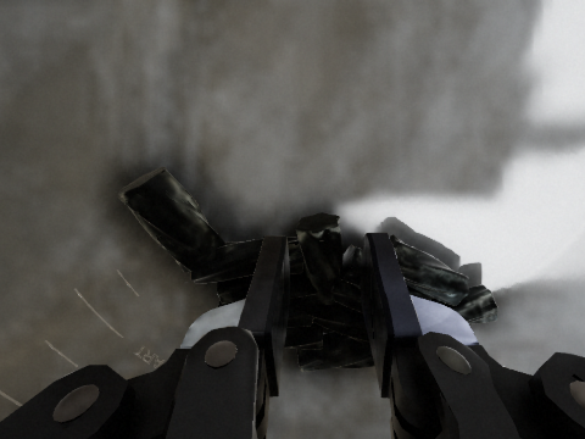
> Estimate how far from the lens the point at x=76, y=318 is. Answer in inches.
Around 3.8 in
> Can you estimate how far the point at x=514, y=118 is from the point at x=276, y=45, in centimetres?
Around 8.4 cm
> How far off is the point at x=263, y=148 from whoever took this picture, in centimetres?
Around 10.7 cm
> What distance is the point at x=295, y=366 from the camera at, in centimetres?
Around 14.8 cm
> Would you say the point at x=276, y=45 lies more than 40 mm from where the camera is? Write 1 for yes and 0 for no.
1
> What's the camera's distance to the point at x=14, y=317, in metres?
Around 0.084 m
